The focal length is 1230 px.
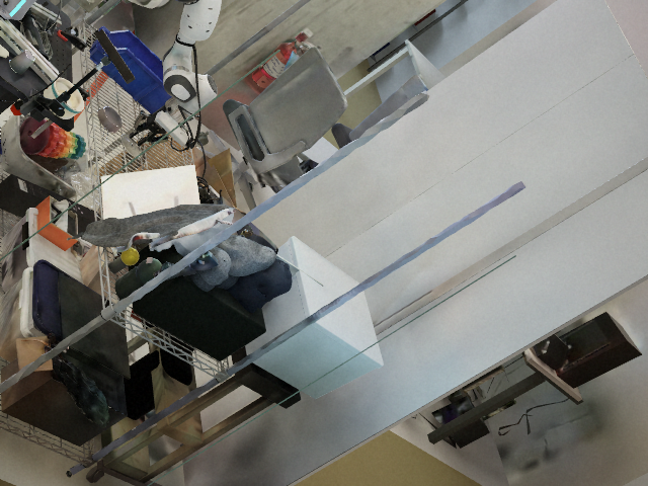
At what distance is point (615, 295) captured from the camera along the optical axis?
151.23 inches

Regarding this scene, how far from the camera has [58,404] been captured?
3.864m

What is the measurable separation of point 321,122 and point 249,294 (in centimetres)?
216.6

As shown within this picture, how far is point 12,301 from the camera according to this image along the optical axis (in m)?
4.039

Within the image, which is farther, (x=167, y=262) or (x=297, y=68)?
(x=297, y=68)

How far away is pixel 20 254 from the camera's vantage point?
4.165 metres

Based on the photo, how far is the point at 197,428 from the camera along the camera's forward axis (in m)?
4.164

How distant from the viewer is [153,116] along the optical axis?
4.096 meters

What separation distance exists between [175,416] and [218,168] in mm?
1649

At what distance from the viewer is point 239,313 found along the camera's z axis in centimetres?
371.5

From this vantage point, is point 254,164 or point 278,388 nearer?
point 278,388

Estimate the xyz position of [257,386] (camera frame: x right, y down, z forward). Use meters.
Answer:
(-0.215, 0.464, 3.968)

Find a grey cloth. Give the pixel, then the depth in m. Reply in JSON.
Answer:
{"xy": [112, 228], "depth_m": 3.711}

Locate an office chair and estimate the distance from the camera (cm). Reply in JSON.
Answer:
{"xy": [307, 105], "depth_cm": 578.3}

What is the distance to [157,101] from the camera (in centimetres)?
441.1

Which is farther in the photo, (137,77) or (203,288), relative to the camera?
(137,77)

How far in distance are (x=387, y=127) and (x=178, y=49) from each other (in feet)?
3.585

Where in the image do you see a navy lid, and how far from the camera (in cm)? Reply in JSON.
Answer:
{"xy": [46, 292], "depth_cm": 400.7}

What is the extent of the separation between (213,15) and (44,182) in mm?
1199

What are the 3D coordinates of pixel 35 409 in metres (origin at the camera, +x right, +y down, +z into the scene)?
(-0.907, 0.524, 3.861)
